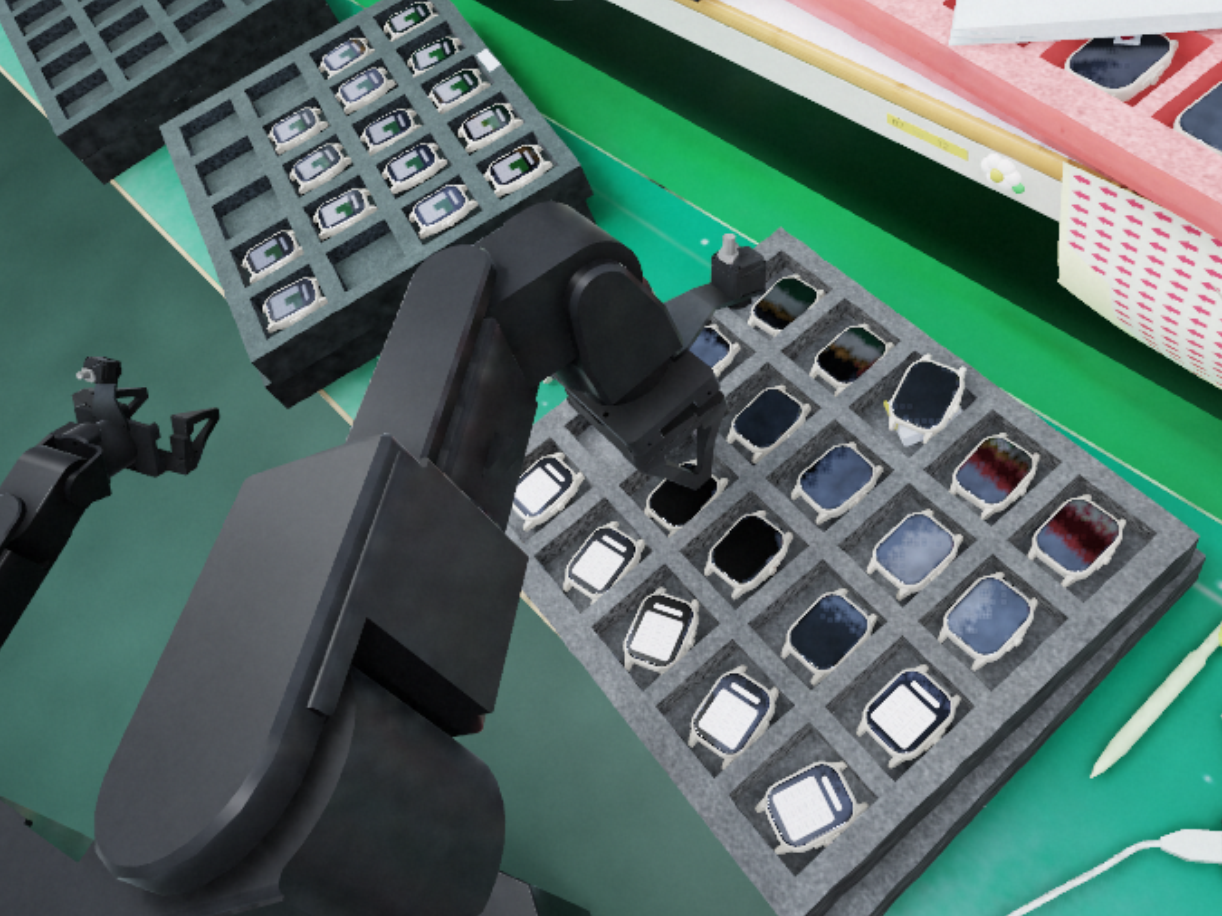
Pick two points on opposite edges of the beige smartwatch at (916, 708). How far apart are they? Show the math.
True size ≈ 4.7 cm
Edge pixels: (879, 745), (939, 686)
Size in pixels = sqrt((939 - 879)^2 + (745 - 686)^2) = 84 px
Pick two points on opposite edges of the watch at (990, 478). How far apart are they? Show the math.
True size ≈ 4.8 cm
Edge pixels: (971, 502), (1019, 446)
Size in pixels = sqrt((1019 - 971)^2 + (502 - 446)^2) = 74 px
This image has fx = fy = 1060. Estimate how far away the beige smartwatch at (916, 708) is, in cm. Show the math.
Distance = focal length * true size / size in pixels = 1060 * 4.7 / 84 = 59.3 cm
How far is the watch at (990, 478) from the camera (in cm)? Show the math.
Distance = focal length * true size / size in pixels = 1060 * 4.8 / 74 = 68.8 cm
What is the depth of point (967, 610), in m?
0.618
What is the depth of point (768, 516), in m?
0.696
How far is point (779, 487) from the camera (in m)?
0.705
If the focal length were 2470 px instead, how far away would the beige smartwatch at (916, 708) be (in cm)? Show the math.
Distance = focal length * true size / size in pixels = 2470 * 4.7 / 84 = 138.2 cm
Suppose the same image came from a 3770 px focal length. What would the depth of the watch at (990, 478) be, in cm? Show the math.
Distance = focal length * true size / size in pixels = 3770 * 4.8 / 74 = 244.5 cm
